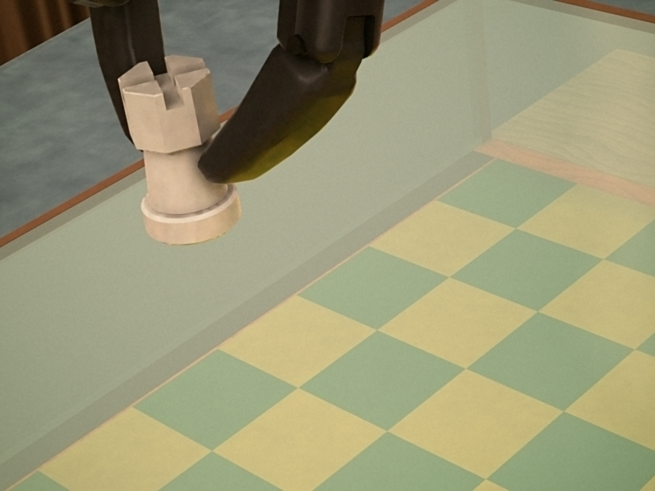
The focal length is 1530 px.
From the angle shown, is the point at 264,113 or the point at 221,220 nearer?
the point at 264,113

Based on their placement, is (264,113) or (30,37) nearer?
(264,113)

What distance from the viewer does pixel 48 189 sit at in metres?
0.658

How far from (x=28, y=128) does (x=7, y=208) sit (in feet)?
0.247

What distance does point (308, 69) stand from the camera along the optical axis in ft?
0.985

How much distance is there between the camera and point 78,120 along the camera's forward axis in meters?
0.712

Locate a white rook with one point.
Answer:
[181,214]

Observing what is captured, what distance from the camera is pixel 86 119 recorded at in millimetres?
712

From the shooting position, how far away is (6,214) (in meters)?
0.644

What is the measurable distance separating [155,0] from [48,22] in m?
1.092

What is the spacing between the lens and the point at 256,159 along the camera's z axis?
1.042ft

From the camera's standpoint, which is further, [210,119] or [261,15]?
[261,15]

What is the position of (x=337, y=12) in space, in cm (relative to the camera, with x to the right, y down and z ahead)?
(0.2, -4.5, 29.2)

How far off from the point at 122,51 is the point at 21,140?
36.5cm

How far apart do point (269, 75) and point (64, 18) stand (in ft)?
3.764

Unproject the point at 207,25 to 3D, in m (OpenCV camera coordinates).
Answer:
(-0.062, -0.114, 0.790)

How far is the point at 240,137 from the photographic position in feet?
1.036

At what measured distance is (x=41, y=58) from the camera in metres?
0.780
